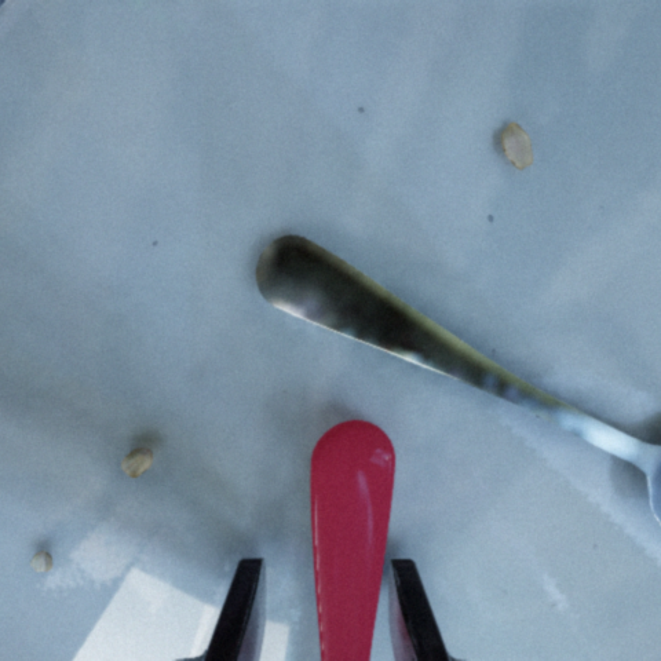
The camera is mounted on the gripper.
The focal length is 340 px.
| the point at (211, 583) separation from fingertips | 3.6 centimetres |
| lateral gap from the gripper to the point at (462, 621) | 4.3 centimetres right |
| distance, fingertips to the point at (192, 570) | 4.2 centimetres |
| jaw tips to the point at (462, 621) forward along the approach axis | 0.7 centimetres |
